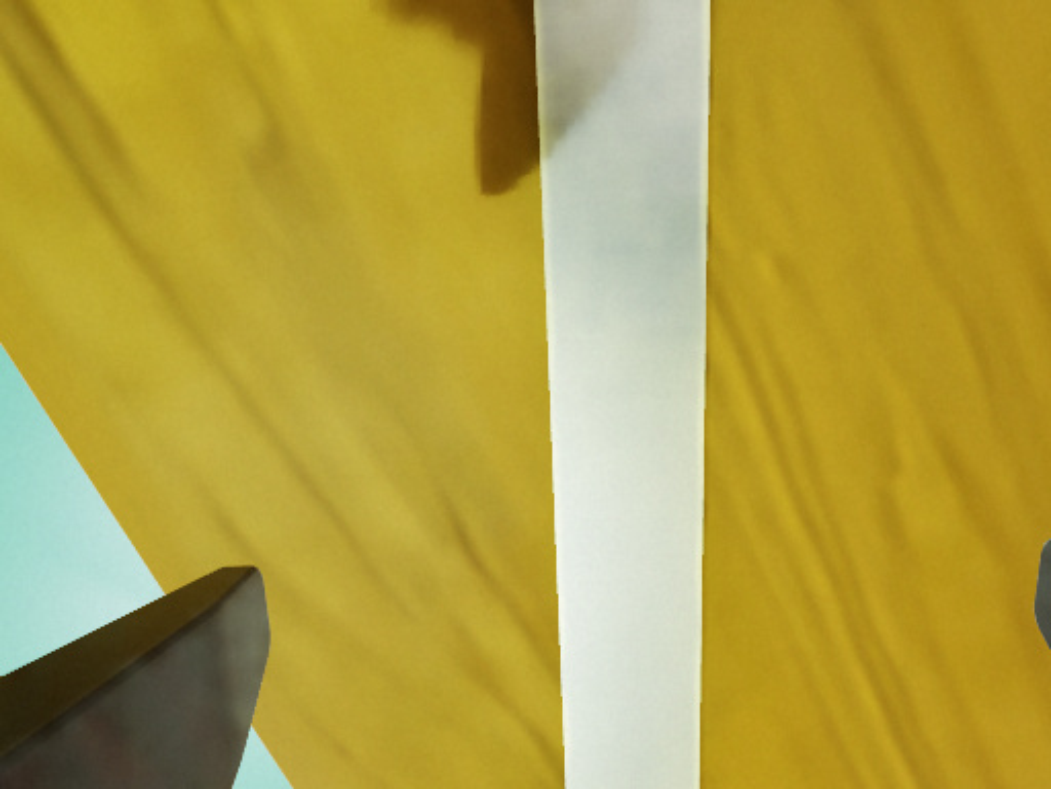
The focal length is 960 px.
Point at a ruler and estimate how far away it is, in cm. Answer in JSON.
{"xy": [637, 728], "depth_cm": 18.6}
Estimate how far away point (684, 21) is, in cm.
14.5
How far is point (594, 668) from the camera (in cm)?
18.2
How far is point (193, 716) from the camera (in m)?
0.088
